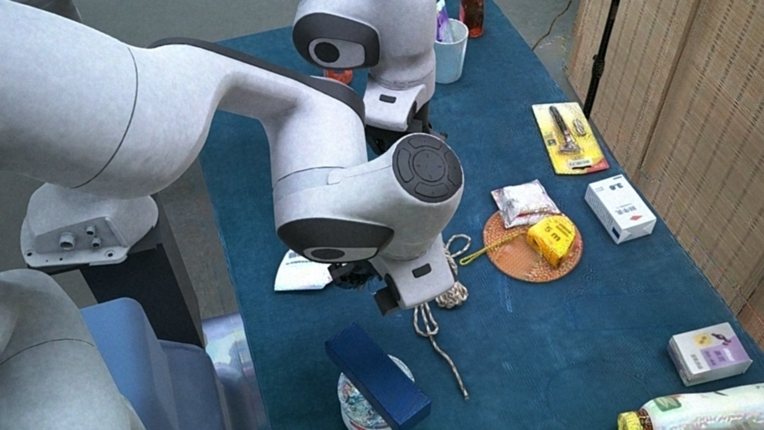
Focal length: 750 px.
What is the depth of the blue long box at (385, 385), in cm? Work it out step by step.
Actual span ≈ 15.9 cm
Edges: (338, 332), (418, 423)
Apparent span = sqrt((418 - 338)^2 + (423 - 332)^2) = 121 px
Distance = focal length * actual span / apparent span = 750 * 15.9 / 121 = 98.6 cm
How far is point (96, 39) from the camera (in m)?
0.485
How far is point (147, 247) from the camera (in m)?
1.224
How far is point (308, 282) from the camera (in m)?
1.156
